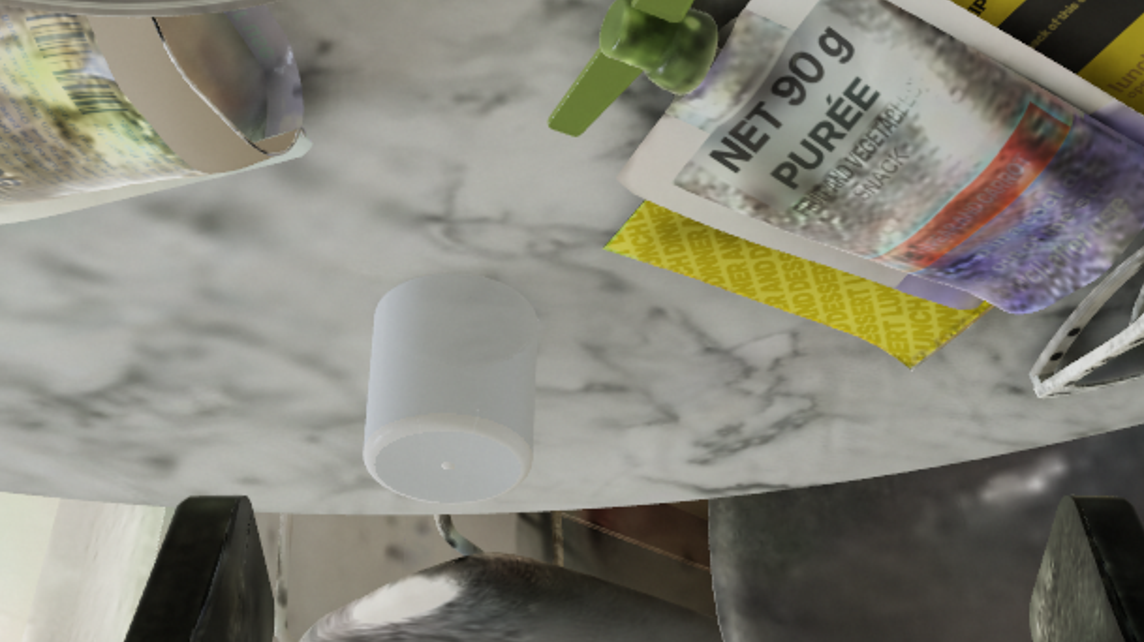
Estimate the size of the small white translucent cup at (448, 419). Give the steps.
True size ≈ 6.4 cm
Edge pixels: (445, 504), (455, 272)
Apparent size = √((455 − 445)² + (504 − 272)²) = 232 px
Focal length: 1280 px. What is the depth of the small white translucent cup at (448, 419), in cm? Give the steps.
Depth = focal length × true size / apparent size = 1280 × 6.4 / 232 = 35.3 cm
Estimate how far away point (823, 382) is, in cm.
39.7
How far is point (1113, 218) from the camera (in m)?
0.295
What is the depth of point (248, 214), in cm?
32.8
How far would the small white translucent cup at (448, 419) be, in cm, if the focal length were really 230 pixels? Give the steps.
Depth = focal length × true size / apparent size = 230 × 6.4 / 232 = 6.3 cm
